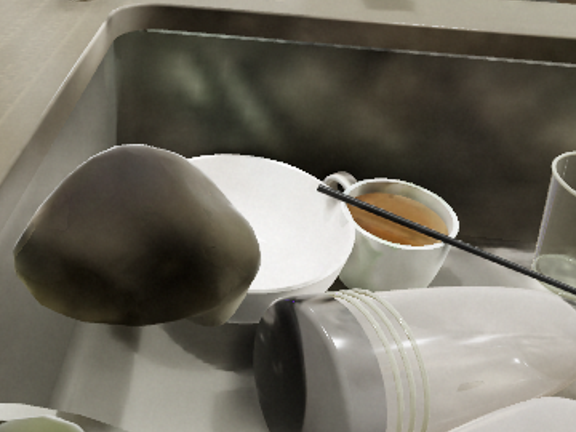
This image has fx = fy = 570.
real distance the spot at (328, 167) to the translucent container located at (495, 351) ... 22.1 centimetres.
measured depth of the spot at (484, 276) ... 51.5 centimetres.
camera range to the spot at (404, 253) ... 42.5 centimetres.
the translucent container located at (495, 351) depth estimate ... 33.8 centimetres.
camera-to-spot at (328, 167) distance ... 50.8 centimetres.
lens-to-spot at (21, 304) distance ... 26.6 centimetres.
